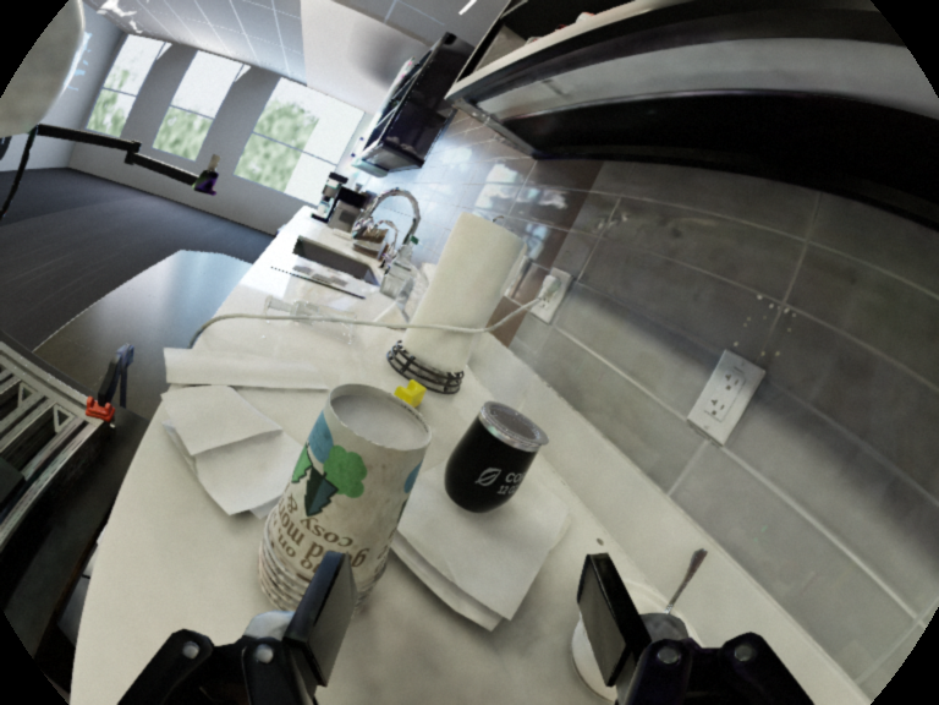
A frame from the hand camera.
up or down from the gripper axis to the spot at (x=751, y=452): down
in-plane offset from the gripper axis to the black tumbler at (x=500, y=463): 0.033 metres to the right; 0.086 metres down
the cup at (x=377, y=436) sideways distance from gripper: 0.049 metres to the left
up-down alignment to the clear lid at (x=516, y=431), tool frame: 0.062 metres down
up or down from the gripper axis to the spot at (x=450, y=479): down
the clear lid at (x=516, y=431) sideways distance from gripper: 0.052 metres to the right
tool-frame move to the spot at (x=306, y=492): 0.086 metres to the left; 0.016 metres down; 0.066 metres forward
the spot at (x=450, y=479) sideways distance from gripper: 0.020 metres to the left
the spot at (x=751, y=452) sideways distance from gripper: 0.359 metres to the right
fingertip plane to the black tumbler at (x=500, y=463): 0.250 metres
